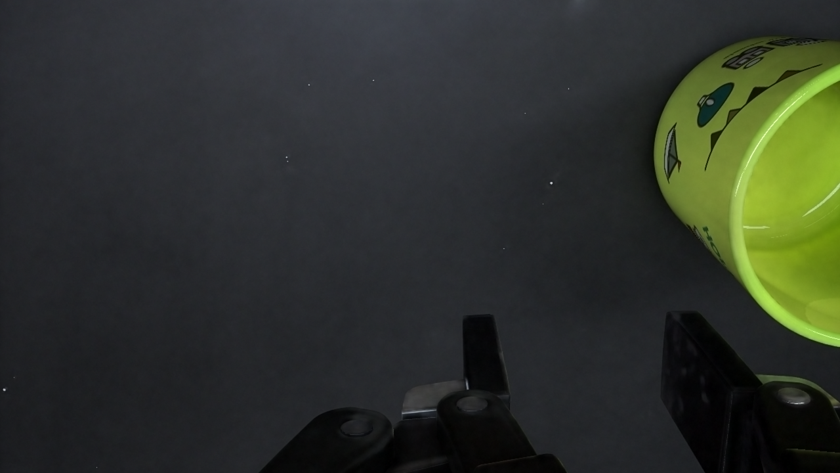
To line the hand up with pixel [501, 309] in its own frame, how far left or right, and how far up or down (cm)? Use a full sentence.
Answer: The sideways and vertical offset from the gripper's axis to pixel [501, 309] is 0.1 cm to the left and 5.3 cm down.
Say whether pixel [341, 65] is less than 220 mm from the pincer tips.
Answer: yes
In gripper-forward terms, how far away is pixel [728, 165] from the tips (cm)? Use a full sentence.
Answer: The gripper's remaining advance to be level with pixel [728, 165] is 6.2 cm.
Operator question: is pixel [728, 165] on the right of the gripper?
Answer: yes
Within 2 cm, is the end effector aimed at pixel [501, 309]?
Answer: no
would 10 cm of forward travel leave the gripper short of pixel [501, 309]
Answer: yes
